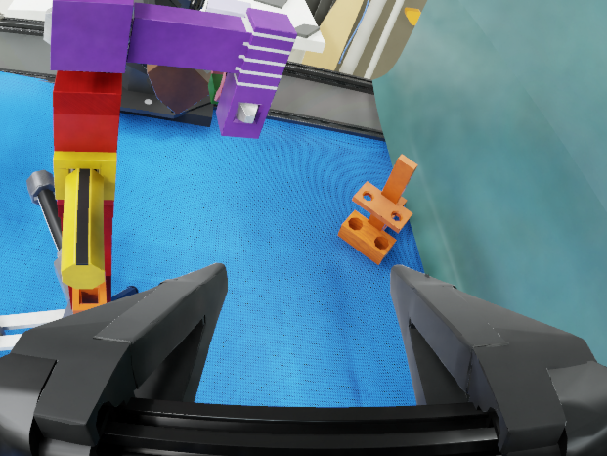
depth of the purple block @ 244,62
Round it.
=> Around 8 inches
depth of the surface at 80,214
Round it.
=> Around 8 inches
depth of the orange bracket @ 379,205
Round it.
=> Around 21 inches
depth of the bow @ 88,130
Round it.
=> Around 8 inches
